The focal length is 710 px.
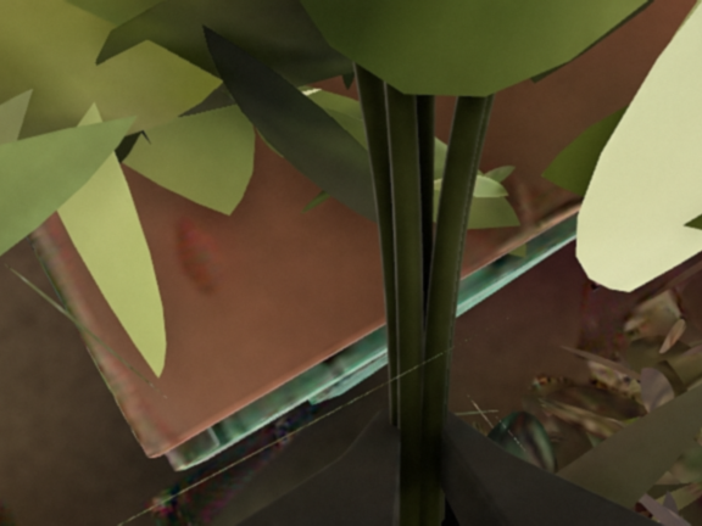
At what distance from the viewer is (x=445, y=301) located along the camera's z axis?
0.100 m

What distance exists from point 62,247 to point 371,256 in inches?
3.10

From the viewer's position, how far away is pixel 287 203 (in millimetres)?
184

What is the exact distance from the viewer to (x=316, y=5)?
2.87 inches

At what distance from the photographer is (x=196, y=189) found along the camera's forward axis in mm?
160

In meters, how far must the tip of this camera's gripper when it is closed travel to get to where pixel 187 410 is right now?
0.069

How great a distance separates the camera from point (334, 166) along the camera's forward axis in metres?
0.132

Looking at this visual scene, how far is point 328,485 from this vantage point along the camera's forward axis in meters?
0.079

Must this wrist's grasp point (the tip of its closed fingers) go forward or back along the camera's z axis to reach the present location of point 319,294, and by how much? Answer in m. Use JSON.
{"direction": "forward", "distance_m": 0.052}

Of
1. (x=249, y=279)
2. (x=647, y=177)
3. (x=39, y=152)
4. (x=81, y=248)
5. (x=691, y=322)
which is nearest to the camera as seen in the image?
(x=647, y=177)

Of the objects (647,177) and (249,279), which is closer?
(647,177)

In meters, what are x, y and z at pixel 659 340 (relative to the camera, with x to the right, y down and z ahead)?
(0.182, 0.046, 0.411)

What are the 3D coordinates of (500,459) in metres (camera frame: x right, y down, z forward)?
(0.019, 0.025, 0.089)

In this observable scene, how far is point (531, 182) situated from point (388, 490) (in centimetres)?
12.5

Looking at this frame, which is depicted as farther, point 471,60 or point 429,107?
point 429,107

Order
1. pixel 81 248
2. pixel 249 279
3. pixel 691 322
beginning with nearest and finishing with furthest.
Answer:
pixel 81 248
pixel 249 279
pixel 691 322

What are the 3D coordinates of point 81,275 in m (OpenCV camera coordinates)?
(-0.068, 0.003, 0.181)

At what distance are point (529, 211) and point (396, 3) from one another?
0.117 m

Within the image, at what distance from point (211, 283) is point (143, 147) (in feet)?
0.140

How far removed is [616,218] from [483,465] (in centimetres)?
3.5

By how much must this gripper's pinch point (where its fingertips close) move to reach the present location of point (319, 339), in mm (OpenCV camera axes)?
(-19, -13, 49)

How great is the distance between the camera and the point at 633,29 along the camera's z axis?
193 mm

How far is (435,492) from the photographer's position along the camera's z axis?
10.8 centimetres

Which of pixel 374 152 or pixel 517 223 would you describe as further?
pixel 517 223

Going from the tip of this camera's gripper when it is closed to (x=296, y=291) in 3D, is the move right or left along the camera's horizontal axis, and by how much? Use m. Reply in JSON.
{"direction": "left", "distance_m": 0.025}

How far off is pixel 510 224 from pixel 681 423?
9.5 cm

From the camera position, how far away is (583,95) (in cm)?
18.9
